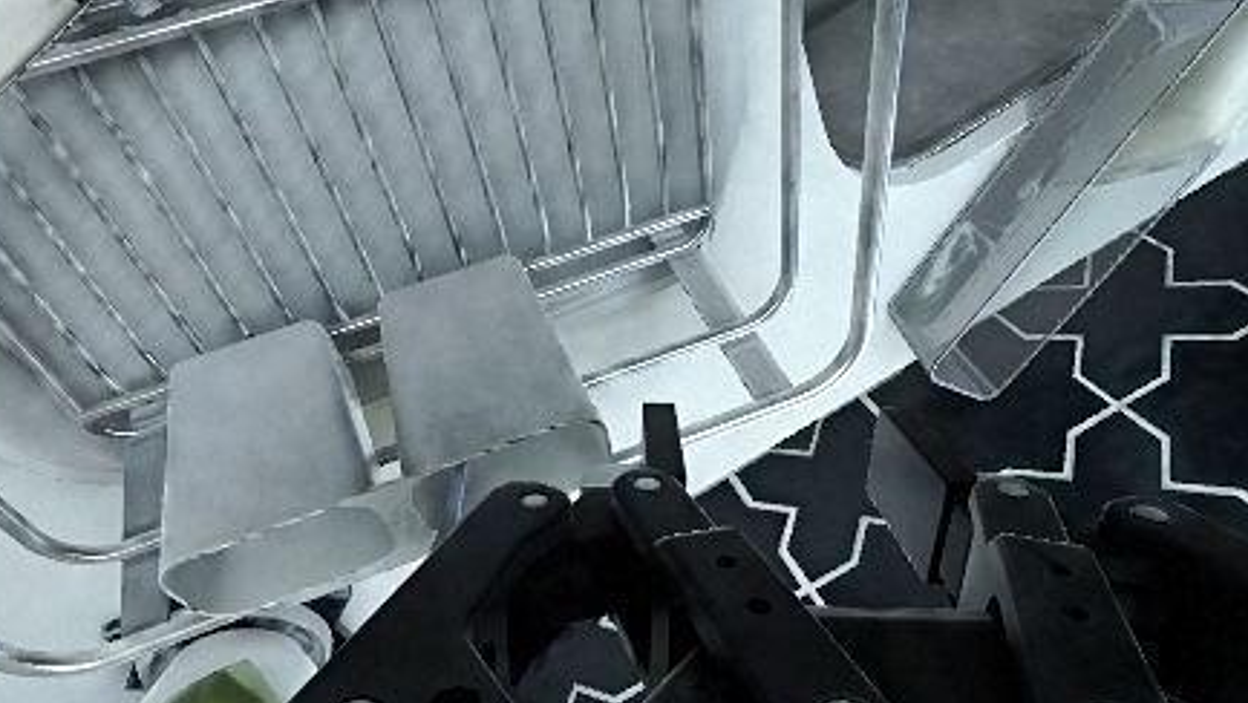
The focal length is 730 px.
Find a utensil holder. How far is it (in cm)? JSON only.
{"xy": [462, 335], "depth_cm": 27.5}
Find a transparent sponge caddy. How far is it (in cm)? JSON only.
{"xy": [969, 283], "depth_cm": 41.2}
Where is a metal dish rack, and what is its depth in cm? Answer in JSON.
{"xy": [762, 384], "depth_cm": 30.4}
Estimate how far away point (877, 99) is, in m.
0.22
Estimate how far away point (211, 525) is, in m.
0.23
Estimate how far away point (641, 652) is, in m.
0.12
